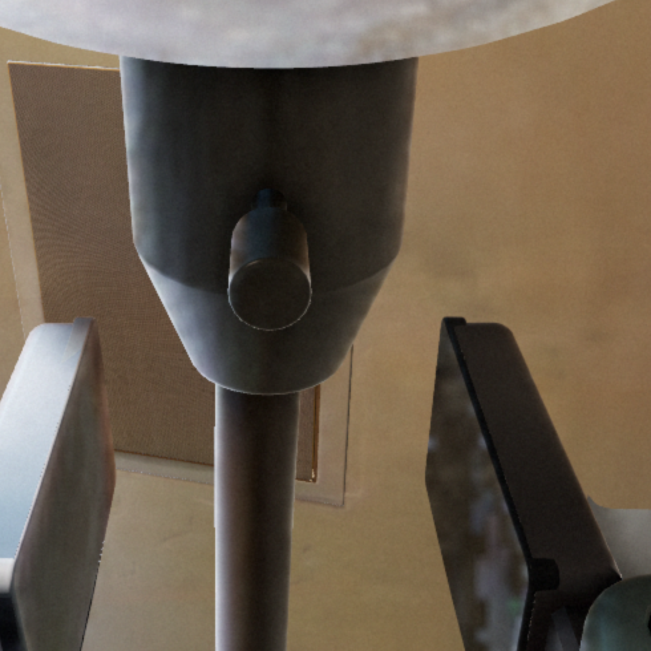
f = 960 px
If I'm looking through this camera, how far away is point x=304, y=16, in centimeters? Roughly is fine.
9 cm, roughly.
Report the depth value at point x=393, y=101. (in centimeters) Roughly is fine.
About 14 cm.
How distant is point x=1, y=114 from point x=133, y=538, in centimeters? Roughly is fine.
Around 38 cm.
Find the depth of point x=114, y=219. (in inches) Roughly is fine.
26 in.
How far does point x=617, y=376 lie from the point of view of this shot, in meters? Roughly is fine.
Point x=617, y=376 sits about 0.66 m away.
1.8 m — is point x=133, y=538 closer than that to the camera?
yes
